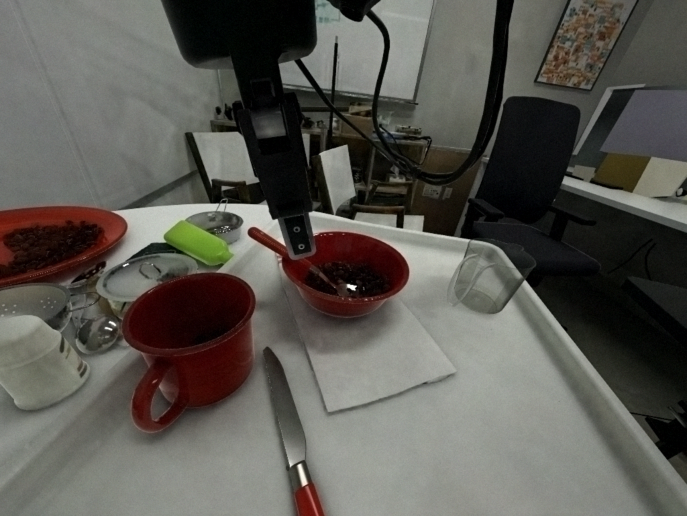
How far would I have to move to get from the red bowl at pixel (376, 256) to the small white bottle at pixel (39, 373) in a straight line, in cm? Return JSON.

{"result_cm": 35.1}

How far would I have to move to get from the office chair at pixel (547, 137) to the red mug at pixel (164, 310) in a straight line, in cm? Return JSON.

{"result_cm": 174.4}

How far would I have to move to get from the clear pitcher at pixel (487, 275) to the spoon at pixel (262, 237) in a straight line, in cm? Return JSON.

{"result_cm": 28.3}

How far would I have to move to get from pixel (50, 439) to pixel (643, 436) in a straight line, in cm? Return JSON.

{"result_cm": 44.0}

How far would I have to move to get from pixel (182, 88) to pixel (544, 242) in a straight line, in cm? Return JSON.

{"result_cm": 198.9}

